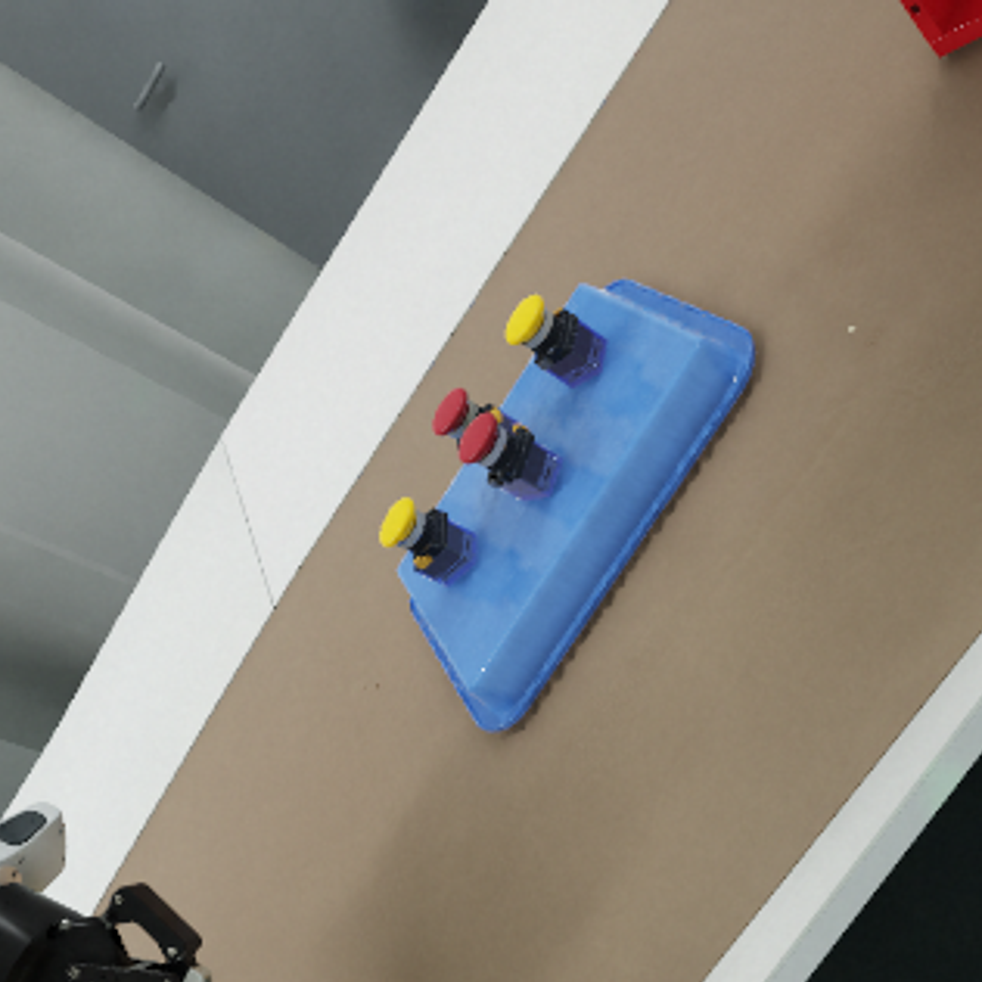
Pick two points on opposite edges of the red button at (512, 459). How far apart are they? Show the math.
True size ≈ 7.1 cm
Edges: (463, 437), (555, 478)
Apparent size = sqrt((555 - 463)^2 + (478 - 437)^2) = 101 px
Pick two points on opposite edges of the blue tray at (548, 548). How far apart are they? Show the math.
True size ≈ 32.5 cm
Edges: (441, 667), (684, 301)
Apparent size = sqrt((684 - 441)^2 + (667 - 301)^2) = 439 px
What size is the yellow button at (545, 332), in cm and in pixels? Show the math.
True size ≈ 7.5 cm
Edges: (514, 310), (601, 372)
Apparent size = sqrt((601 - 514)^2 + (372 - 310)^2) = 107 px
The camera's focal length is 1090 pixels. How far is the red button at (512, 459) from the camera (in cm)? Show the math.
Depth = focal length * true size / apparent size = 1090 * 7.1 / 101 = 76.6 cm
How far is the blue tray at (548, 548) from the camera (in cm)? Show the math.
Depth = focal length * true size / apparent size = 1090 * 32.5 / 439 = 80.7 cm
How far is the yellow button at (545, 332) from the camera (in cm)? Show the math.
Depth = focal length * true size / apparent size = 1090 * 7.5 / 107 = 76.4 cm
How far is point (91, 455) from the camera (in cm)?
234.6
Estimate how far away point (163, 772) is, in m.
1.29
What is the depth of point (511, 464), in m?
0.76
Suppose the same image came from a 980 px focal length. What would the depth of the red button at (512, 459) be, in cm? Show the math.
Depth = focal length * true size / apparent size = 980 * 7.1 / 101 = 68.9 cm
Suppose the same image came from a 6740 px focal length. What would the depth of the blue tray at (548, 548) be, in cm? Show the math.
Depth = focal length * true size / apparent size = 6740 * 32.5 / 439 = 499.0 cm
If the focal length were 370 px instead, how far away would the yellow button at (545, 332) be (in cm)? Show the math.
Depth = focal length * true size / apparent size = 370 * 7.5 / 107 = 25.9 cm
